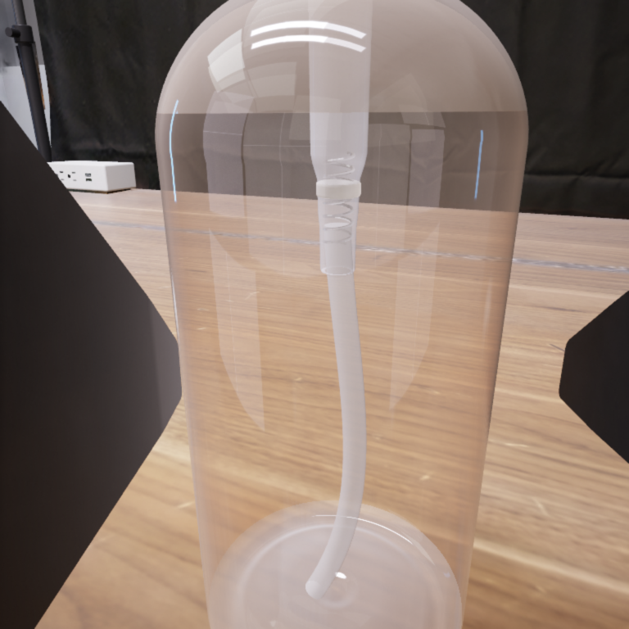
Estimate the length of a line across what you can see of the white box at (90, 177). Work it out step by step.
Physical span ≈ 5.6 cm
Endpoints: (90, 193), (92, 161)
Span in the image = √((92 − 90)² + (193 − 161)²) = 32 px
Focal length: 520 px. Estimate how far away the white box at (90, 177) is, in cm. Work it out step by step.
Depth = focal length × physical span ÷ span in the image = 520 × 5.6 ÷ 32 = 91.0 cm
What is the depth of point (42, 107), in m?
1.034
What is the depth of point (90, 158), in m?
1.019
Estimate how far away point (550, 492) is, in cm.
18.9
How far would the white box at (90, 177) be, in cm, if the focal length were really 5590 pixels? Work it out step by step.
Depth = focal length × physical span ÷ span in the image = 5590 × 5.6 ÷ 32 = 978.2 cm
